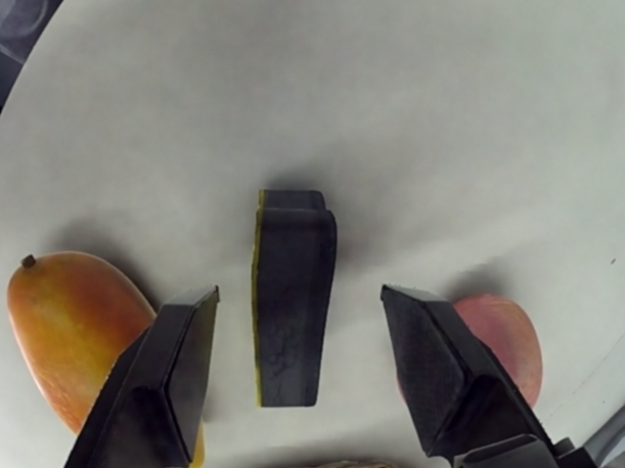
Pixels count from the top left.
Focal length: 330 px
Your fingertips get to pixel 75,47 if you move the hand 77 mm to the left, 83 mm up and 21 mm forward.
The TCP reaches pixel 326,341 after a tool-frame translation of 14 mm to the right, 36 mm down and 17 mm forward.
